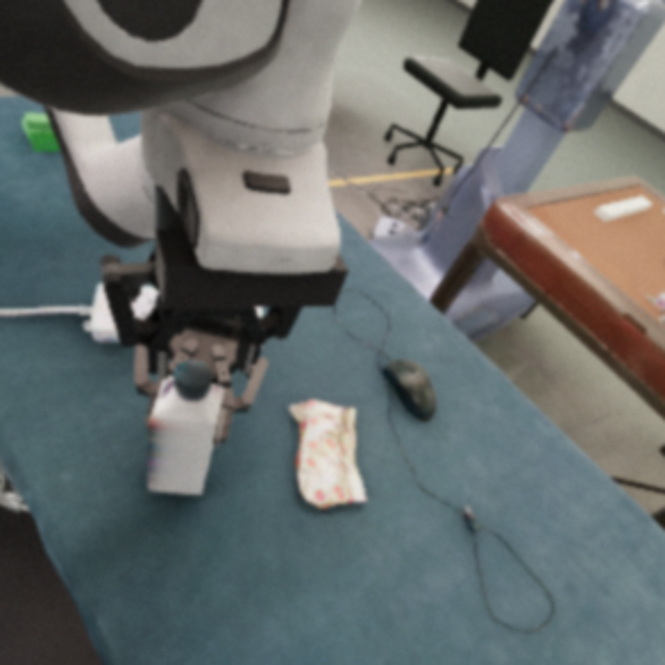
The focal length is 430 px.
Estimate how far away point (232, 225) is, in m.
0.18
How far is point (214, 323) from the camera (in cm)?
45.5
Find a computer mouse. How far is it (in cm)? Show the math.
Pixel: (400, 377)
Edge pixels: (395, 358), (432, 417)
Size in pixels = √((432 - 395)² + (417 - 358)²) = 70 px
Actual size ≈ 11.3 cm
Depth = focal length · actual size / size in pixels = 430 · 11.3 / 70 = 69.4 cm
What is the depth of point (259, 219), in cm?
18.3
